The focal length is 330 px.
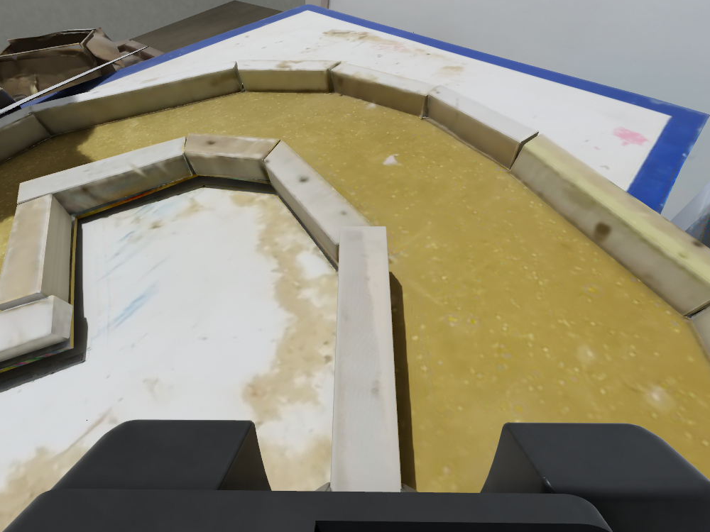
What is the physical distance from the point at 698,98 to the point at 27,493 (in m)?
1.10

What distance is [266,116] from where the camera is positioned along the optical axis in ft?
1.18

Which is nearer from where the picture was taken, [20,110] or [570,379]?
[570,379]

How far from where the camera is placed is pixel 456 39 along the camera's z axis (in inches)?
37.21

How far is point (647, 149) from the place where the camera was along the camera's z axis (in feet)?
1.07

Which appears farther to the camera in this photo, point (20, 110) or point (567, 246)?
point (20, 110)

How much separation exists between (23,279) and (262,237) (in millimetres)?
146

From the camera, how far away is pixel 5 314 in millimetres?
192

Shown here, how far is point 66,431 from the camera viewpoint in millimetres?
181

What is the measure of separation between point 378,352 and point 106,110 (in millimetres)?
410

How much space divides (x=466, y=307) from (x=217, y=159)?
0.23 metres

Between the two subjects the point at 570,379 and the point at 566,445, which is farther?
the point at 570,379

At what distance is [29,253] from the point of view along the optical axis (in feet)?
0.70

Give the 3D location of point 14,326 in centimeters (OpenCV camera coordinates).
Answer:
(-19.4, 3.5, 18.8)

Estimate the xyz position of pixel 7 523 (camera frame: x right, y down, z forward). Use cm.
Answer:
(-16.5, 12.2, 15.7)

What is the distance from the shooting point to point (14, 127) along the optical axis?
329mm

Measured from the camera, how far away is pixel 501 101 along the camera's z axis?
1.272ft
